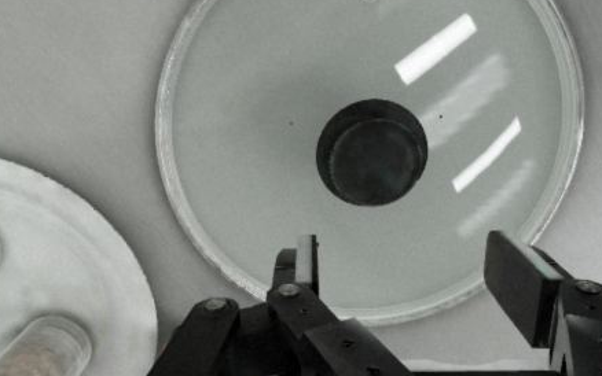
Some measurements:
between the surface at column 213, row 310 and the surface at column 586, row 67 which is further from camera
The surface at column 586, row 67.
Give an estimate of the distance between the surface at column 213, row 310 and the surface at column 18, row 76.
Approximately 240 mm.
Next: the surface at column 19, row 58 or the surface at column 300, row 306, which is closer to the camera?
The surface at column 300, row 306.
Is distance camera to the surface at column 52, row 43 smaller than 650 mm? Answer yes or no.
Yes.
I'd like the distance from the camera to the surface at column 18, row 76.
Approximately 270 mm.
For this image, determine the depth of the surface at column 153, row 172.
Approximately 287 mm.
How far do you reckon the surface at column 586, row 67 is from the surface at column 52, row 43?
Approximately 308 mm.
